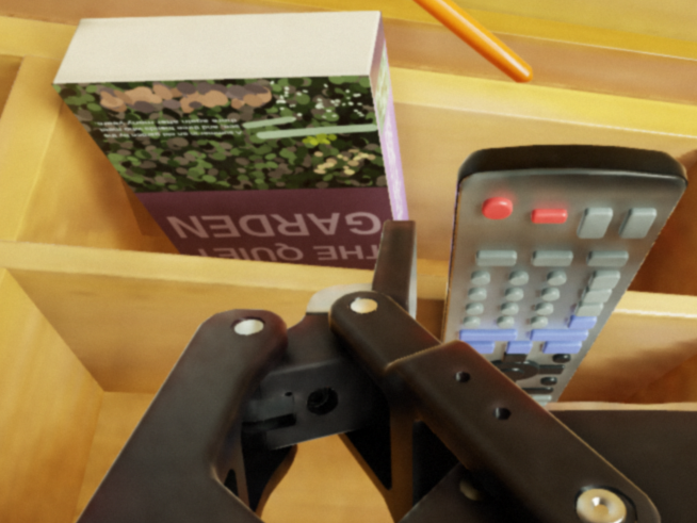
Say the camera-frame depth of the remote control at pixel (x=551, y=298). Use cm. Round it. That's 19 cm.
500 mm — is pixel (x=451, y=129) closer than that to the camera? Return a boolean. true
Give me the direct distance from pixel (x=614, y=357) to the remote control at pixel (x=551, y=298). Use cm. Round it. Roughly 11 cm in a straight line.
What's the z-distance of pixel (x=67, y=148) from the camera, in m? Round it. Around 0.28 m.
